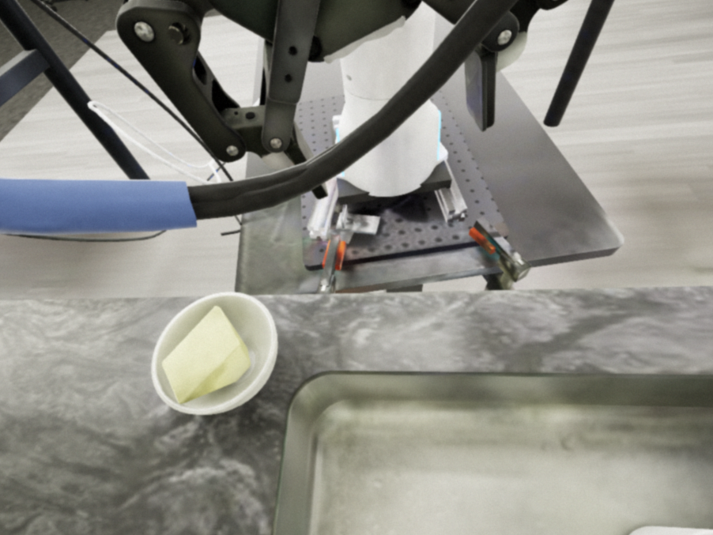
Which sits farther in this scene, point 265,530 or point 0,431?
point 0,431

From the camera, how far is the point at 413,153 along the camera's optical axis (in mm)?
479

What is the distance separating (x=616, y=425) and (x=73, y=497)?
1.856ft

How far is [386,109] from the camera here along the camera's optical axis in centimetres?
7.0

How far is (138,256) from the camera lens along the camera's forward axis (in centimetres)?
151.7

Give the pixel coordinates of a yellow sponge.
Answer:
[188,370]

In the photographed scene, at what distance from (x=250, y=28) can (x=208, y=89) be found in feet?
0.10

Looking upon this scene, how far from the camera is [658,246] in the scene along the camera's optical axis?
4.317ft

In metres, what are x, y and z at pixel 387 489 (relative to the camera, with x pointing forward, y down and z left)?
(0.389, 0.258, -0.035)

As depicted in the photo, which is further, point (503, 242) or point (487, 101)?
point (503, 242)

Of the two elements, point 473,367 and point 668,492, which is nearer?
point 473,367

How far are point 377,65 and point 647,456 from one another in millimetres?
526

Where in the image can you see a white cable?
[111, 124]

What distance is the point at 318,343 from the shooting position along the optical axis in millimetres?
347

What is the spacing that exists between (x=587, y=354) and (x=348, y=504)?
0.979 ft

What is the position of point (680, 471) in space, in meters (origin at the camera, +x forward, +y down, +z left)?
(0.381, 0.222, -0.349)

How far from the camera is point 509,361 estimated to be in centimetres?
32.2

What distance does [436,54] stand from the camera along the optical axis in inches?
2.48

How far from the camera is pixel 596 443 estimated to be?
0.40 metres
